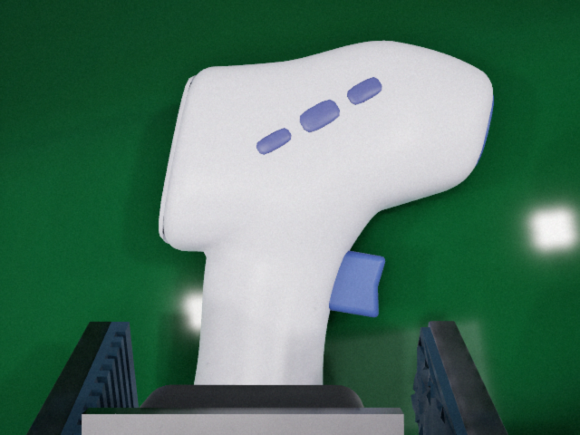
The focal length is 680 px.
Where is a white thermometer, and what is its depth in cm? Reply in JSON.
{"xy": [309, 170], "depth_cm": 17.6}
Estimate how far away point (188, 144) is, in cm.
17.5
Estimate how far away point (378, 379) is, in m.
0.205
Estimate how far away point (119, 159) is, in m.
0.213
